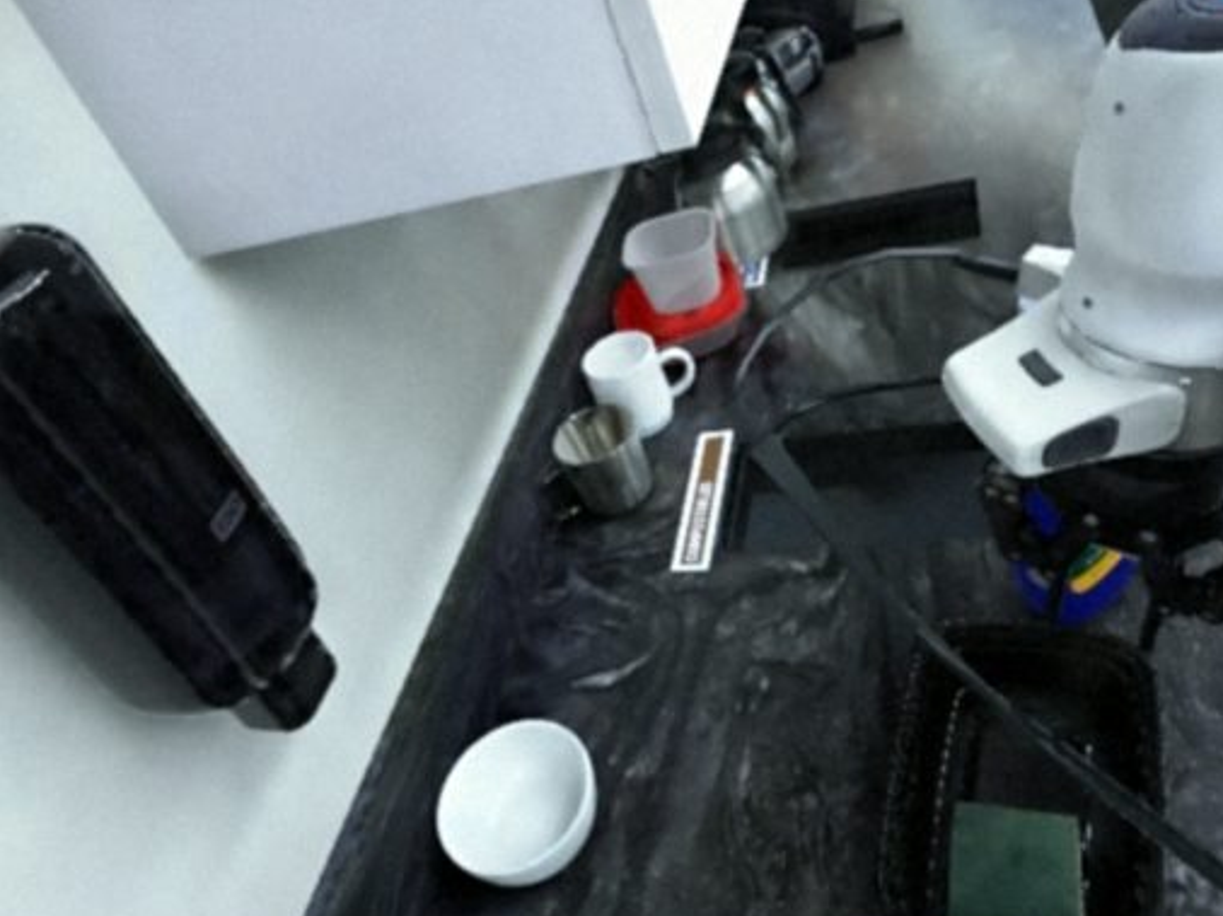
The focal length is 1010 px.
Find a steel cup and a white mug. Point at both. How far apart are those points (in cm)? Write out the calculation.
Steel cup: pixel (593, 443), depth ≈ 102.9 cm
White mug: pixel (605, 366), depth ≈ 108.9 cm
Difference across the image ≈ 8.0 cm
Depth difference = 108.9 - 102.9 = 6.0 cm
Straight-line distance = √(difference across the image² + depth difference²) = √(8.0² + 6.0²) = 10.0 cm
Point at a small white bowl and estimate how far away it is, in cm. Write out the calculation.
Pixel: (537, 810)
Edges: (516, 723), (516, 883)
Size in the image = 883 - 723 = 160 px
True size ≈ 11.7 cm
Depth = focal length × true size / size in the image = 1010 × 11.7 / 160 = 73.9 cm
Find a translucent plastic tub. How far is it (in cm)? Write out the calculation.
Pixel: (668, 247)
Edges: (636, 272), (715, 253)
Size in the image = √((715 - 636)² + (272 - 253)²) = 81 px
True size ≈ 8.9 cm
Depth = focal length × true size / size in the image = 1010 × 8.9 / 81 = 111.0 cm
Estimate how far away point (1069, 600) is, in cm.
70.7
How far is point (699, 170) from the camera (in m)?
1.214
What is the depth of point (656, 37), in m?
0.462
